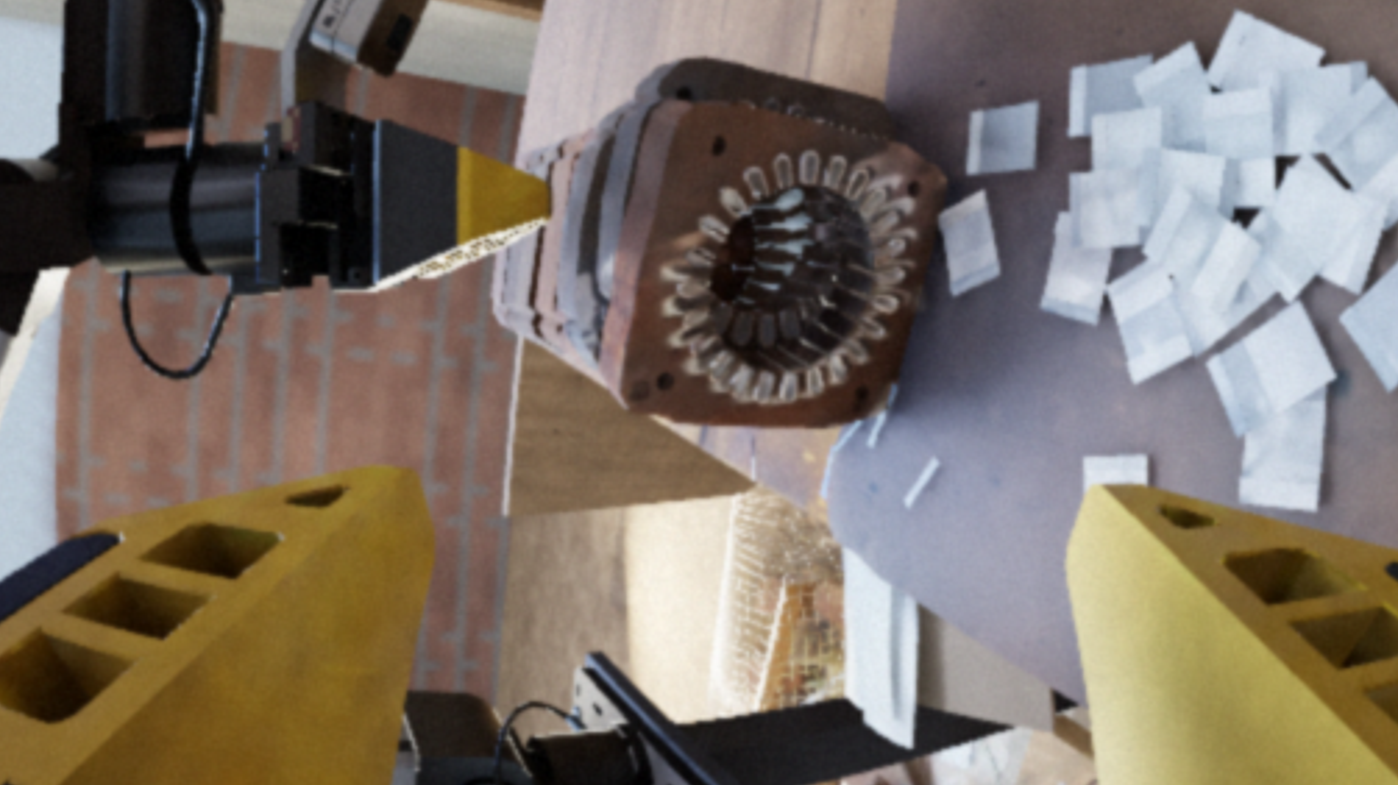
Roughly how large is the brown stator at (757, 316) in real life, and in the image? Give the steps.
True size: about 11.6 cm
Edge pixels: (731, 425), (805, 119)
Size in the image = sqrt((805 - 731)^2 + (425 - 119)^2) = 315 px
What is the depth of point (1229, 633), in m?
0.06
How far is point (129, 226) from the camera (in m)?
0.29
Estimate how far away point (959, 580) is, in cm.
32.0
